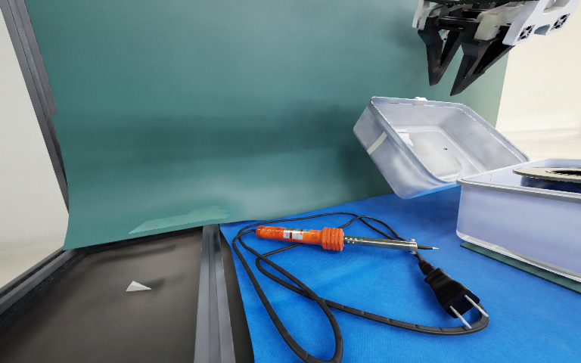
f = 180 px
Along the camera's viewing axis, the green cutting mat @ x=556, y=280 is 154 mm out.
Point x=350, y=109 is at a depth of 396 mm.
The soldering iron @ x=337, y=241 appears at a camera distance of 201 mm.
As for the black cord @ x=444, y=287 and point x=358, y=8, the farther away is point x=358, y=8.
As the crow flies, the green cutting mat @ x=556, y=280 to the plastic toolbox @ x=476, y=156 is 364 mm.
